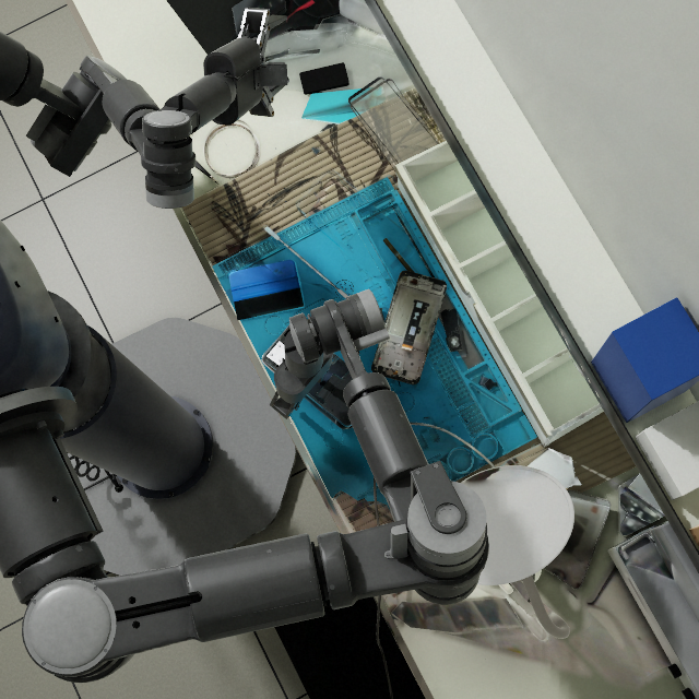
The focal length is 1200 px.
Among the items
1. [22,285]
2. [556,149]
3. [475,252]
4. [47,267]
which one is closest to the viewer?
[22,285]

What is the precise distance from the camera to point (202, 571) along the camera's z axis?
114.1 cm

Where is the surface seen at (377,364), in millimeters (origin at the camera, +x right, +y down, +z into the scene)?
(40, 21, 1739)

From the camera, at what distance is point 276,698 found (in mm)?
2383

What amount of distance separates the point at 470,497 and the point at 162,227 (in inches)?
63.63

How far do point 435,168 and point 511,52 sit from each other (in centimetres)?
30.0

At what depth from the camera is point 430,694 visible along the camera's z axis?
167.5 cm

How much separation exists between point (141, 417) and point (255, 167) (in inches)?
17.11

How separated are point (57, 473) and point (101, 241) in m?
1.443

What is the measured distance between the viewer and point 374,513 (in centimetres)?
171.1

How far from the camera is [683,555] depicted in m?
1.493

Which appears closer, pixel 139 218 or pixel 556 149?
pixel 556 149

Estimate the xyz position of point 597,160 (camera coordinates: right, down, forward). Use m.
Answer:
(0.293, -0.224, 1.415)

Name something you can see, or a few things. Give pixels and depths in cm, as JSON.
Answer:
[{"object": "white desk lamp", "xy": [536, 526], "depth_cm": 146.1}, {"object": "translucent plastic bag", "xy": [309, 51], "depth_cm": 186.7}, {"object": "tall blue box", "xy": [655, 357], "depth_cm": 135.4}]

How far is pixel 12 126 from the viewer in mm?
2677

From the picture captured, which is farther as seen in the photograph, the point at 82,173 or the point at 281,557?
the point at 82,173

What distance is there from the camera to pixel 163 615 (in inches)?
45.38

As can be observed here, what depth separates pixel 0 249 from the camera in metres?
1.252
